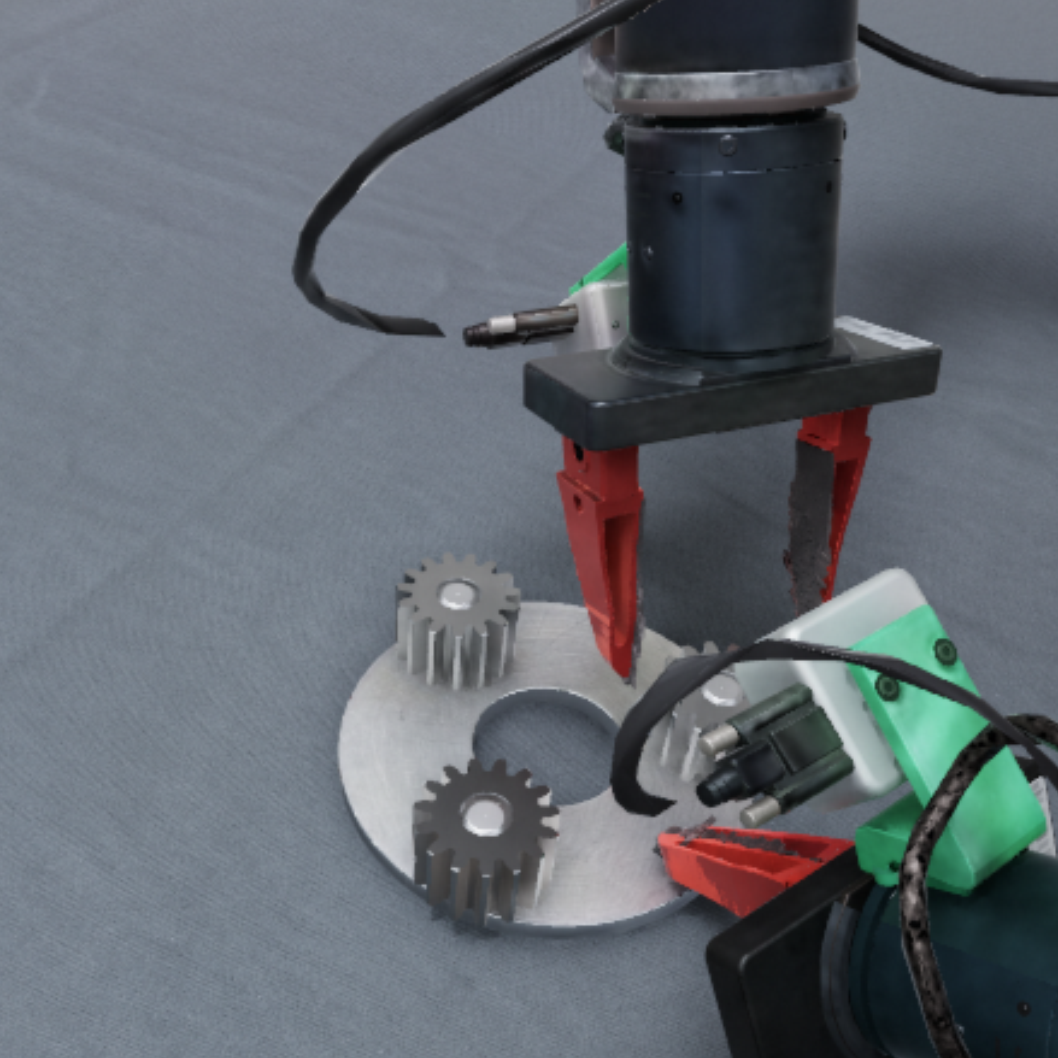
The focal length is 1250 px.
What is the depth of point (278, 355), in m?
0.575
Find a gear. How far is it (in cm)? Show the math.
Pixel: (512, 856)
Edges: (485, 771), (485, 925)
Span in the image = 925 - 771 = 154 px
True span ~ 4.4 cm
Depth = focal length * true span / span in the image = 1250 * 4.4 / 154 = 35.7 cm
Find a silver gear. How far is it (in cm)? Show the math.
Pixel: (430, 637)
Edges: (457, 561), (457, 689)
Span in the image = 689 - 561 = 128 px
True span ~ 4.5 cm
Depth = focal length * true span / span in the image = 1250 * 4.5 / 128 = 43.9 cm
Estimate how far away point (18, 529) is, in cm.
47.7
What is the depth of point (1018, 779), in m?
0.274
